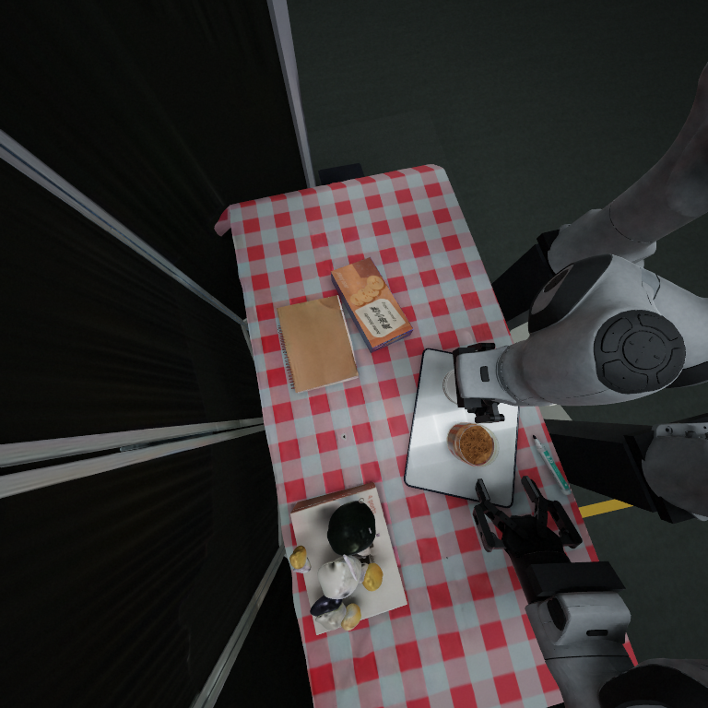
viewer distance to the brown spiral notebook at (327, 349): 58.5 cm
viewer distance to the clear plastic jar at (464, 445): 50.2 cm
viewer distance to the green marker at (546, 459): 53.3 cm
